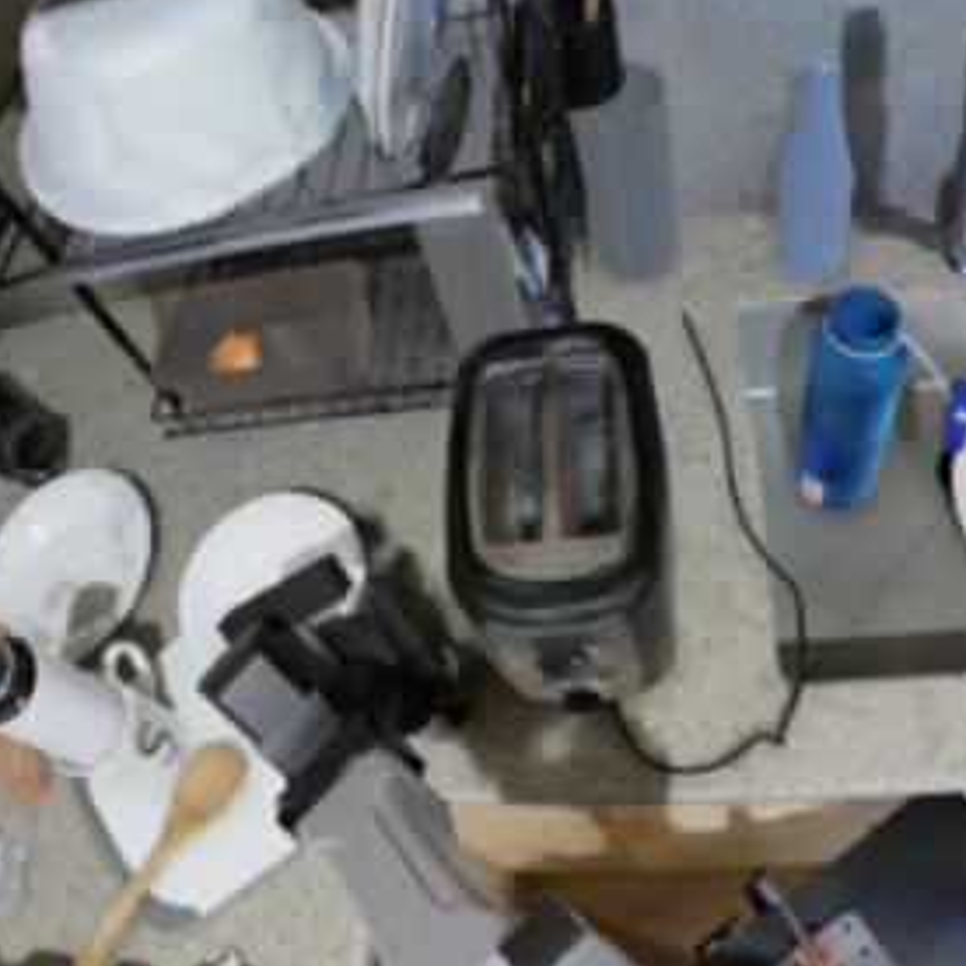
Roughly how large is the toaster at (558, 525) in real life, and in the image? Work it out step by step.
True size ≈ 29.0 cm
Edge pixels: (552, 326), (564, 706)
Size in the image = √((564 − 552)² + (706 − 326)²) = 380 px
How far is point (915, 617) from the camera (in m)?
0.862
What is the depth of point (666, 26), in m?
0.704
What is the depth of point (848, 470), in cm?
84.4
